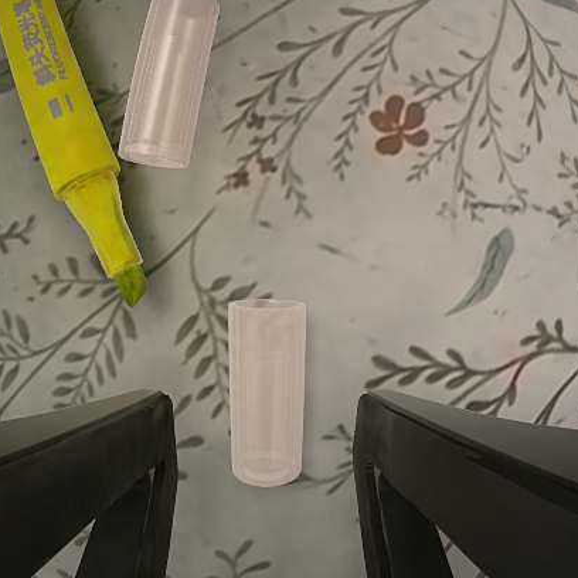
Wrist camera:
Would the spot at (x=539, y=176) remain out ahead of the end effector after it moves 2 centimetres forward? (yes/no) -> Yes.
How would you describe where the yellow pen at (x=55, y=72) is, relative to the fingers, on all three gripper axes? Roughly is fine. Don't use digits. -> Four centimetres to the left, six centimetres up and two centimetres forward.
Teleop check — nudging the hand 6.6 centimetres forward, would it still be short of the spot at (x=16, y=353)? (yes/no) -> No.
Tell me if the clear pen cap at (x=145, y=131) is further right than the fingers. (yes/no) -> No.
